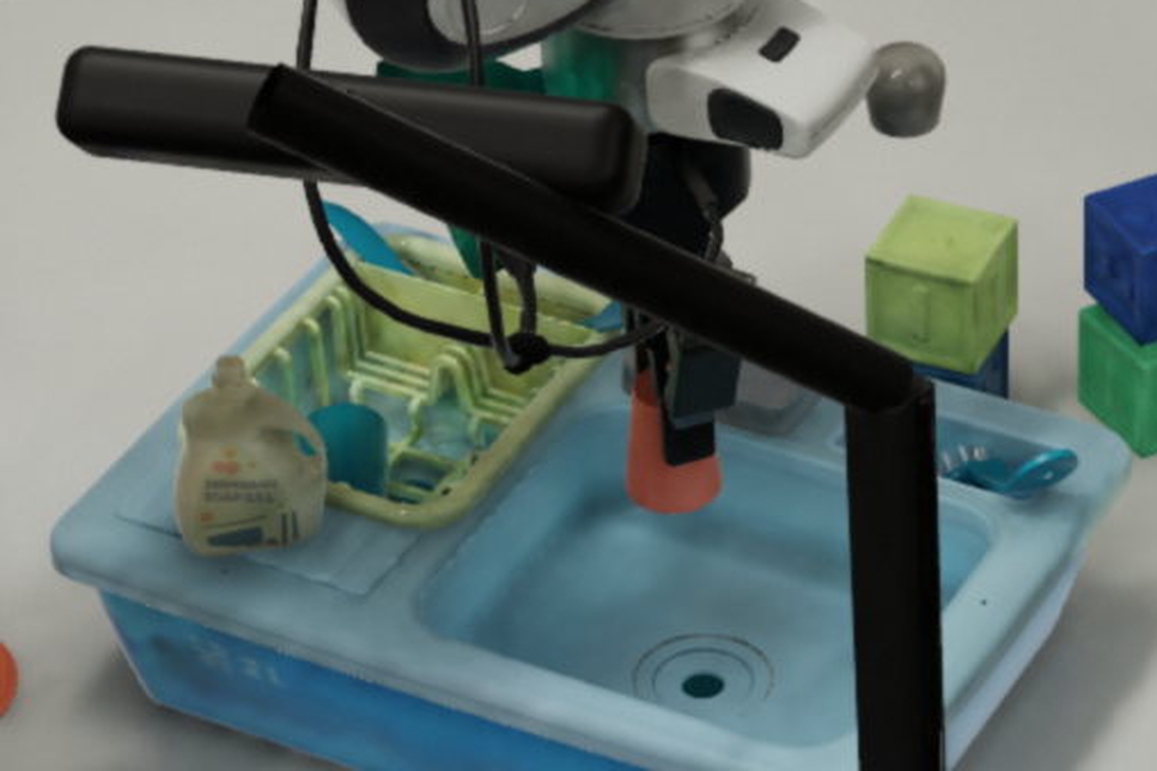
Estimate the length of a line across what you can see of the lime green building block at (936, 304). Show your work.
Real size: about 7.4 cm
Edge pixels: (923, 362), (959, 205)
Size in the image = sqrt((959 - 923)^2 + (362 - 205)^2) = 161 px
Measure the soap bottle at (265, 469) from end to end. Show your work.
Real size: about 6.2 cm
Edge pixels: (176, 469), (326, 469)
Size in the image = 326 - 176 = 150 px
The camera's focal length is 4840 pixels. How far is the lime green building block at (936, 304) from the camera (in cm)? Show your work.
Depth = focal length * real size / size in the image = 4840 * 7.4 / 161 = 222.5 cm
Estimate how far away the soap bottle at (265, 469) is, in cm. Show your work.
Depth = focal length * real size / size in the image = 4840 * 6.2 / 150 = 200.1 cm
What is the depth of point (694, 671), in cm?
205.1
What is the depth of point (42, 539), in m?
2.195
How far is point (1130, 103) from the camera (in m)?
2.458
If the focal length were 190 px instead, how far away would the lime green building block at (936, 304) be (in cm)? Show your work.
Depth = focal length * real size / size in the image = 190 * 7.4 / 161 = 8.7 cm
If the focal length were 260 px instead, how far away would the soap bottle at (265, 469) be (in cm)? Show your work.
Depth = focal length * real size / size in the image = 260 * 6.2 / 150 = 10.7 cm
